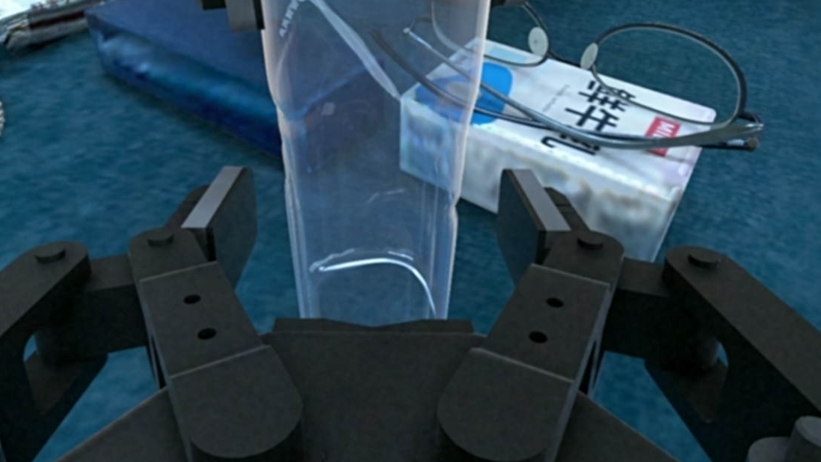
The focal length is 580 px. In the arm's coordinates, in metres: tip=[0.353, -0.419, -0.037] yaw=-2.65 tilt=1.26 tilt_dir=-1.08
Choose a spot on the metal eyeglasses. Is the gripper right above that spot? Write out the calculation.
Metal eyeglasses: at (689, 73)
Spot straight below the gripper: (376, 332)
Gap right in the image ≈ 0.105 m
Gap up in the image ≈ 0.056 m
Image right, in the arm's axes = (cos(yaw), sin(yaw)) = (cos(-2.65), sin(-2.65)) = (-0.882, -0.472)
Image up, in the arm's axes = (-sin(yaw), cos(yaw)) = (0.472, -0.882)
Move = gap right × image right + gap up × image up = 0.105 × (-0.882, -0.472) + 0.056 × (0.472, -0.882) = (-0.066, -0.099) m
Goal = tip + move = (0.353, -0.419) + (-0.066, -0.099) = (0.287, -0.518) m
Length of the move = √((-0.066)² + (-0.099)²) = 0.119 m
Lined up (within 0.02 m)? 0.119 ≥ 0.02, so no
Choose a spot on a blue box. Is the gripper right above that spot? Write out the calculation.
Blue box: at (221, 104)
Spot straight below the gripper: (376, 332)
Gap right in the image ≈ -0.072 m
Gap up in the image ≈ 0.109 m
Image right, in the arm's axes = (cos(yaw), sin(yaw)) = (cos(-2.65), sin(-2.65)) = (-0.882, -0.472)
Image up, in the arm's axes = (-sin(yaw), cos(yaw)) = (0.472, -0.882)
Move = gap right × image right + gap up × image up = -0.072 × (-0.882, -0.472) + 0.109 × (0.472, -0.882) = (0.115, -0.062) m
Goal = tip + move = (0.353, -0.419) + (0.115, -0.062) = (0.468, -0.481) m
Length of the move = √(0.115² + (-0.062)²) = 0.131 m
Lined up (within 0.02 m)? 0.131 ≥ 0.02, so no
